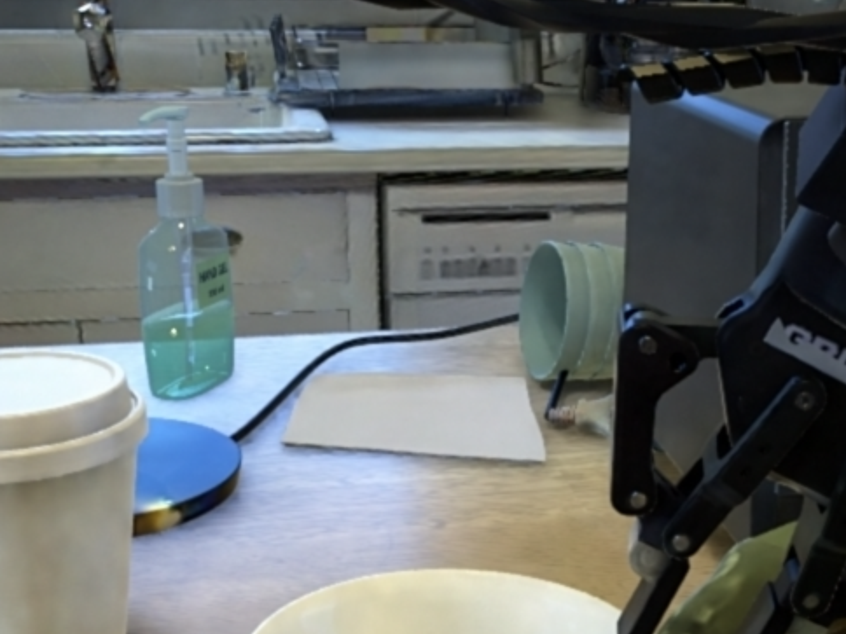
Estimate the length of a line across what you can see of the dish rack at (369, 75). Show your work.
True size ~ 36.3 cm
Edge pixels: (276, 63), (513, 78)
Size in the image = sqrt((513 - 276)**2 + (78 - 63)**2) = 237 px
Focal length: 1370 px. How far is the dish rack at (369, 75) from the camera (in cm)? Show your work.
Depth = focal length * true size / size in the image = 1370 * 36.3 / 237 = 209.8 cm
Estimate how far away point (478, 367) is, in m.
0.91
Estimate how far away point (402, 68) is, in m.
2.06
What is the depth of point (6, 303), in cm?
177.9
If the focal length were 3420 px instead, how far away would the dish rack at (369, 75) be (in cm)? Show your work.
Depth = focal length * true size / size in the image = 3420 * 36.3 / 237 = 523.8 cm
